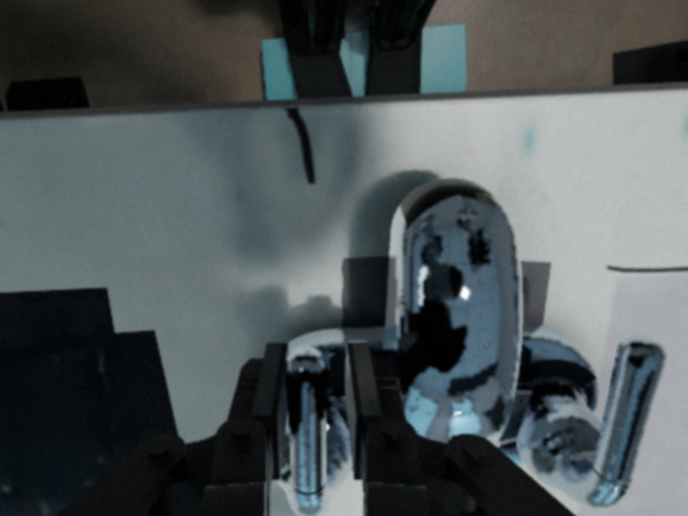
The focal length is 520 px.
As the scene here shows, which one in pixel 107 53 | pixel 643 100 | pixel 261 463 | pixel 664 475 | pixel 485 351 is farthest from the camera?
pixel 107 53

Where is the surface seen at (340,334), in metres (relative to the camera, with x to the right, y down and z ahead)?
(-0.001, 0.031, 0.212)

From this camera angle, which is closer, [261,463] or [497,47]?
[261,463]

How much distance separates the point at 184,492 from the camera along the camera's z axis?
0.390 ft

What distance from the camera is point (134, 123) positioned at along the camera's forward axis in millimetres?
182

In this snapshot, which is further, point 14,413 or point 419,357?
point 14,413

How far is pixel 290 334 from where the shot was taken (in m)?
0.219

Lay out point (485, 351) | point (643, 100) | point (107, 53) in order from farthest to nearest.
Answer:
point (107, 53) → point (643, 100) → point (485, 351)

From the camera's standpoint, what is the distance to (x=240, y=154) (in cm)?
18.8

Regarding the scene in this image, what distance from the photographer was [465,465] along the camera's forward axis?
118 millimetres

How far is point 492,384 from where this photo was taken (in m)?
0.159

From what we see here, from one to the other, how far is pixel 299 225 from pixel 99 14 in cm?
81.1

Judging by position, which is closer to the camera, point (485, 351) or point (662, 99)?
point (485, 351)

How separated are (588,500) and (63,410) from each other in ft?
0.699

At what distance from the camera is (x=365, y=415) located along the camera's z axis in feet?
0.440

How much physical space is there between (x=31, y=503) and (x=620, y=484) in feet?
0.847

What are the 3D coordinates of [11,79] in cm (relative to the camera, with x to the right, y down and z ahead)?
(-55.4, -29.7, 84.6)

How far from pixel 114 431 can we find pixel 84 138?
13.3cm

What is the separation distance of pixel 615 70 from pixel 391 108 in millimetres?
862

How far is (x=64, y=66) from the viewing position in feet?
2.763

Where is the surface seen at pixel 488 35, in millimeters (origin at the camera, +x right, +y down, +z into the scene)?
(232, -360, 857)

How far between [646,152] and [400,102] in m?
0.092

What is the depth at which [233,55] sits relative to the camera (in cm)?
84.9
